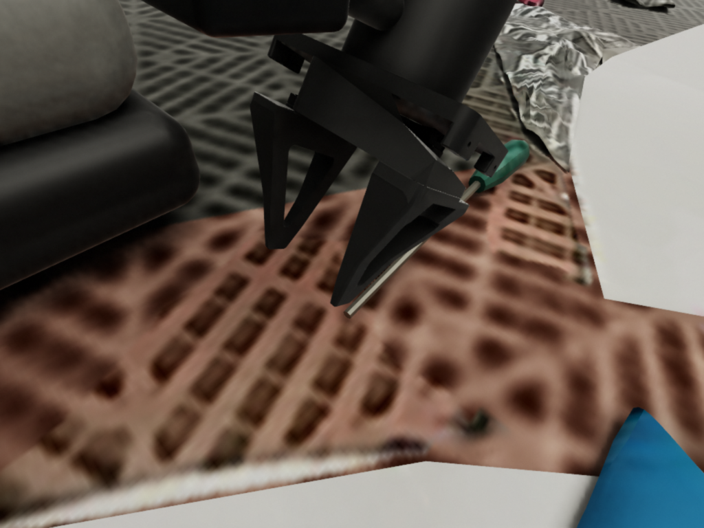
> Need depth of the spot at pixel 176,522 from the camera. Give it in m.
~0.160 m
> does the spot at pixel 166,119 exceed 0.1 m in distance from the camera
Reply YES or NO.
YES
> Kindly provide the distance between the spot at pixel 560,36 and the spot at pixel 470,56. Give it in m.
~0.785 m
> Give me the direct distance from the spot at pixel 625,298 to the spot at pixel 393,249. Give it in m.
~0.207 m
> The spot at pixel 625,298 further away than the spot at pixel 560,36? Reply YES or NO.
NO
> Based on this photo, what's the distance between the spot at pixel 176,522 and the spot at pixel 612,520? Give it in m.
~0.201 m
